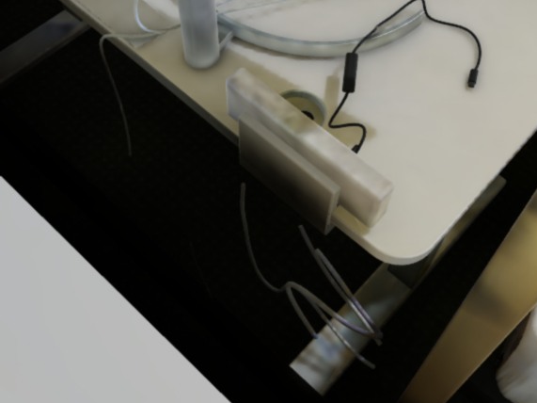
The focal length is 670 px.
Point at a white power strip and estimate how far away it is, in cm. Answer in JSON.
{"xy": [310, 156], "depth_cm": 70.6}
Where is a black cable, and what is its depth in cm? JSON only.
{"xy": [352, 59], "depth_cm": 80.3}
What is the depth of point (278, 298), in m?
1.505
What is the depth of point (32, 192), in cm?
162.0
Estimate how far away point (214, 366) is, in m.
1.417
